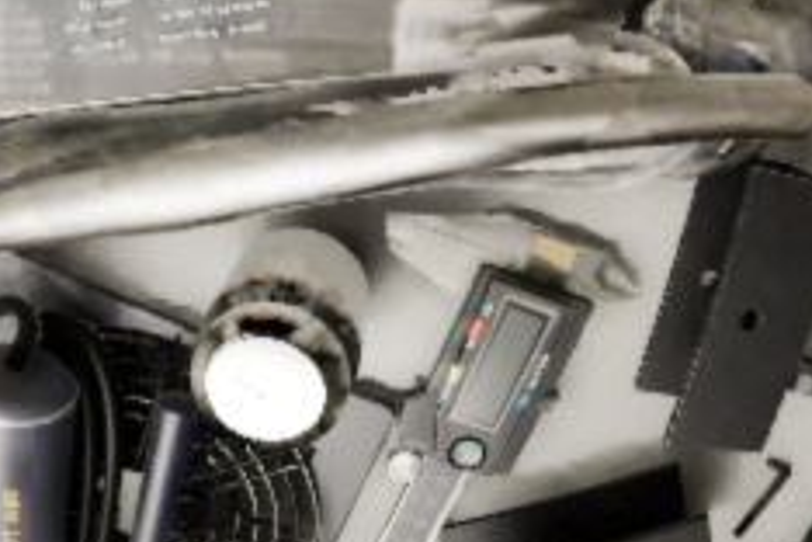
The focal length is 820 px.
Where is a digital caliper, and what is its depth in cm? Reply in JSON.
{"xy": [518, 283], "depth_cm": 21.4}
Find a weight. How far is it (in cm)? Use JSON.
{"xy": [300, 373], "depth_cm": 16.5}
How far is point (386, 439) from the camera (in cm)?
23.5
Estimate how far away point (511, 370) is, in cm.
21.7
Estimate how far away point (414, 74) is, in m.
0.19
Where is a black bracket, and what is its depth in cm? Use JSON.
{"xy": [779, 255], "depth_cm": 18.6}
